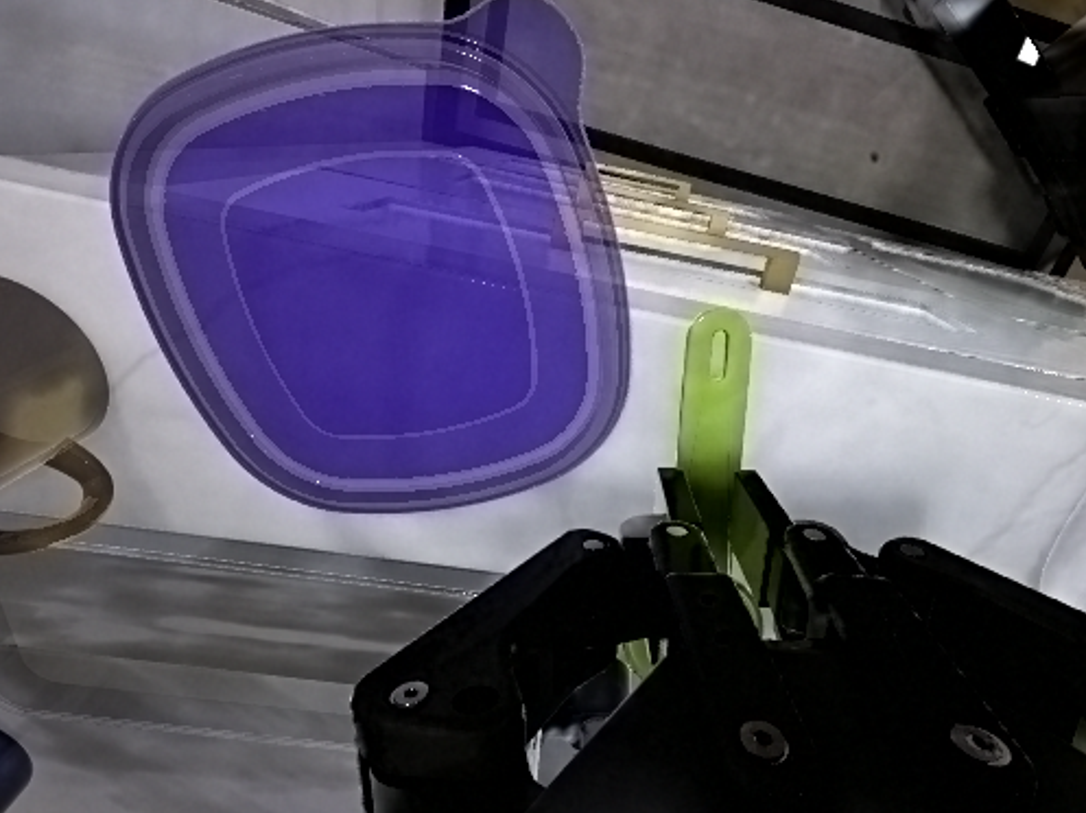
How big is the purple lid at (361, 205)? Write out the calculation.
Physical span ≈ 17.3 cm
Endpoints: (326, 26), (422, 511)
Apparent span = sqrt((422 - 326)^2 + (511 - 26)^2) = 494 px
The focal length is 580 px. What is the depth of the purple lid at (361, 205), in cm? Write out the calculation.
Distance from the camera = focal length * physical span / apparent span = 580 * 17.3 / 494 = 20.3 cm
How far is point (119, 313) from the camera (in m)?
0.219
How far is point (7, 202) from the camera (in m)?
0.203
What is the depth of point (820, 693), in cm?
8.3
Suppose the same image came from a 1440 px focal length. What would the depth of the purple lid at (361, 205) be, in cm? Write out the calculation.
Distance from the camera = focal length * physical span / apparent span = 1440 * 17.3 / 494 = 50.4 cm
